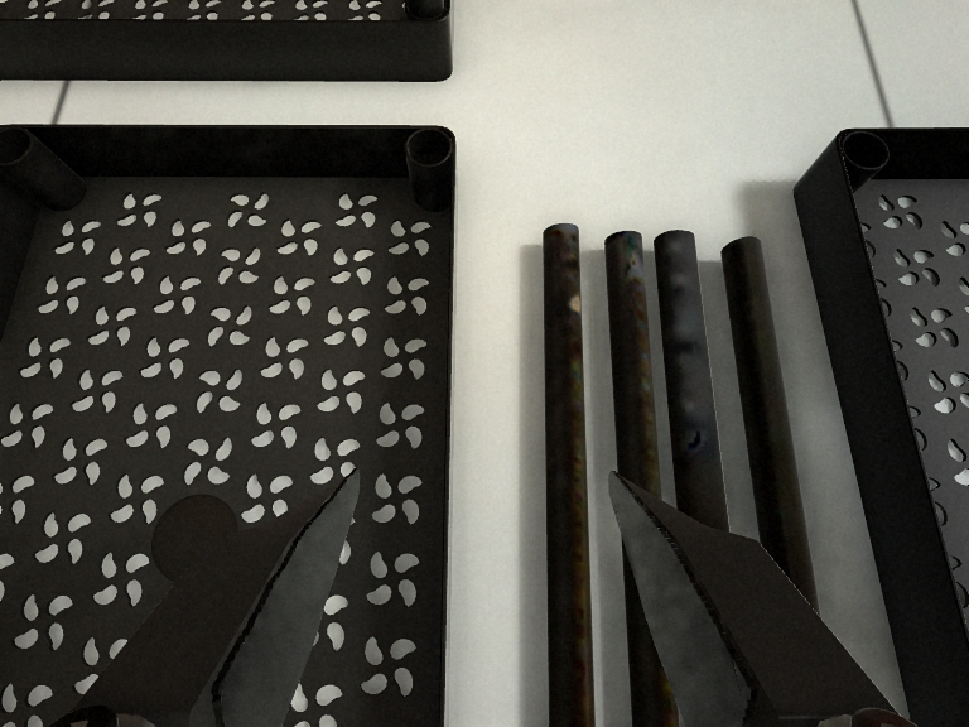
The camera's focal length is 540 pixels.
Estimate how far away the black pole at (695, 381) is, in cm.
22.8
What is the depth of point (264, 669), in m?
0.061
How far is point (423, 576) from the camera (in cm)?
21.9
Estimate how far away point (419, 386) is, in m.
0.244
